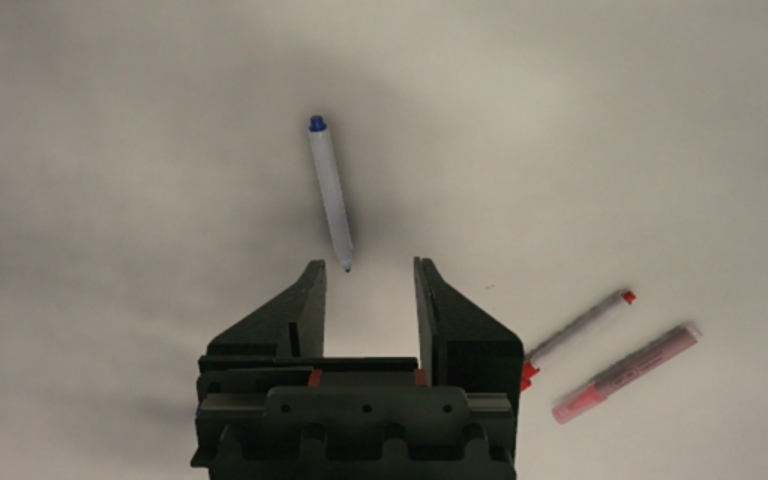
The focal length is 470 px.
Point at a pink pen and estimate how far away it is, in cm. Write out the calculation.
Location: (636, 368)
Edges: (597, 391), (698, 330)
Size in pixels = √((698 − 597)² + (391 − 330)²) = 118 px
Actual size ≈ 7.5 cm
Distance = focal length × actual size / size in pixels = 470 × 7.5 / 118 = 29.9 cm
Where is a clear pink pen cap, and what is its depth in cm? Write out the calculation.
Location: (560, 411)
Edges: (553, 417), (598, 392)
Size in pixels = √((598 − 553)² + (417 − 392)²) = 51 px
Actual size ≈ 3.8 cm
Distance = focal length × actual size / size in pixels = 470 × 3.8 / 51 = 35.0 cm
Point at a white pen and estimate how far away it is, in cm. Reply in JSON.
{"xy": [333, 218], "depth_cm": 23.2}
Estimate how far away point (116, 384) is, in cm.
32.2
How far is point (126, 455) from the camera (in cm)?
37.8
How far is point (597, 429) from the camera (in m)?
0.38
